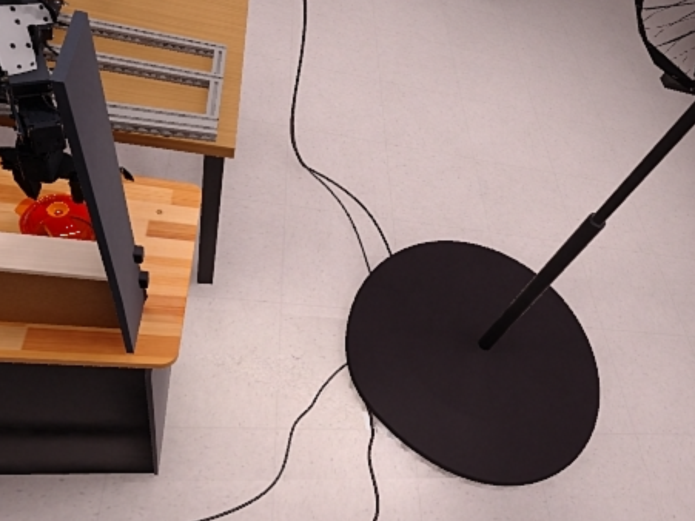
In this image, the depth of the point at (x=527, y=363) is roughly 1.4 metres.
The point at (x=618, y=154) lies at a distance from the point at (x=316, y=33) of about 1.2 metres.
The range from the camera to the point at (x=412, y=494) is 1.2 metres.
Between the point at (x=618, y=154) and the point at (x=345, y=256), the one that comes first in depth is the point at (x=345, y=256).
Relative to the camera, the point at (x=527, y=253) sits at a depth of 1.7 metres.
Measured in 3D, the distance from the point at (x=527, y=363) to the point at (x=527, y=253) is 0.4 metres.
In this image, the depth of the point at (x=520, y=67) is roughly 2.3 metres.
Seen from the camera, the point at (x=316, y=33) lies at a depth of 2.1 metres.
